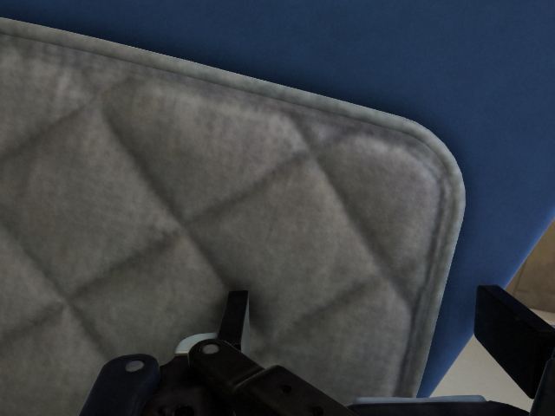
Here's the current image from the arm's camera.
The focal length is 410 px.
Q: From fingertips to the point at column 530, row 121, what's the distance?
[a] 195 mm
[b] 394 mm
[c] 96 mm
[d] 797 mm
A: [c] 96 mm
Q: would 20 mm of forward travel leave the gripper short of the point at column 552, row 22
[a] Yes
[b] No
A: [b] No
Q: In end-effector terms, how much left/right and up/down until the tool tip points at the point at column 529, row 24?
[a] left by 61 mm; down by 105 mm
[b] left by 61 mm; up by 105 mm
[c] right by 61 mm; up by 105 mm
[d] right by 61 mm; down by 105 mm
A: [c] right by 61 mm; up by 105 mm
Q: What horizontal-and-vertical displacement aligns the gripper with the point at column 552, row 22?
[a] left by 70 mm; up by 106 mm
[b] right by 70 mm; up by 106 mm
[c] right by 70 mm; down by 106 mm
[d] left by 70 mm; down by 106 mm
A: [b] right by 70 mm; up by 106 mm
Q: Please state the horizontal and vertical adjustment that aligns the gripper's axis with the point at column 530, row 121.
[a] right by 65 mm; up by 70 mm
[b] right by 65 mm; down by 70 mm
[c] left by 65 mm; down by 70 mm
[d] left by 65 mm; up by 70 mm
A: [a] right by 65 mm; up by 70 mm
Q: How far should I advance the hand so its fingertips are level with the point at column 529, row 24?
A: 6 mm.
